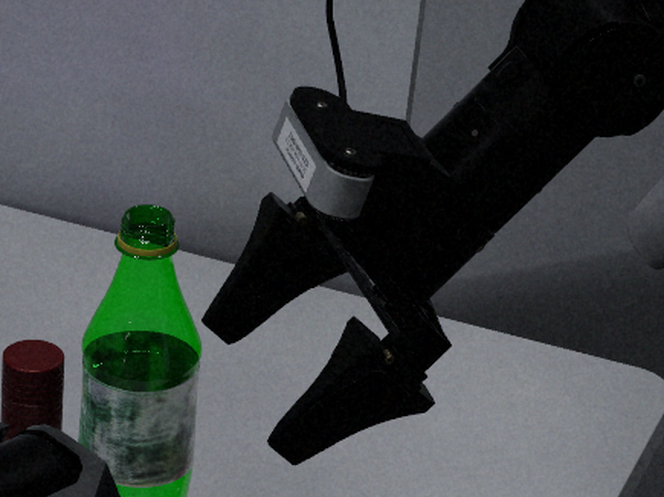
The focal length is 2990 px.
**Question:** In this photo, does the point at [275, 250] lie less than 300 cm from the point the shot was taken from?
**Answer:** Yes

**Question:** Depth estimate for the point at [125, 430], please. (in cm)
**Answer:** Roughly 155 cm

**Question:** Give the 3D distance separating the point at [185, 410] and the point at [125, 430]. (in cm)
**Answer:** Roughly 3 cm

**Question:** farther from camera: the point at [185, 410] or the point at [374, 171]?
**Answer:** The point at [185, 410]

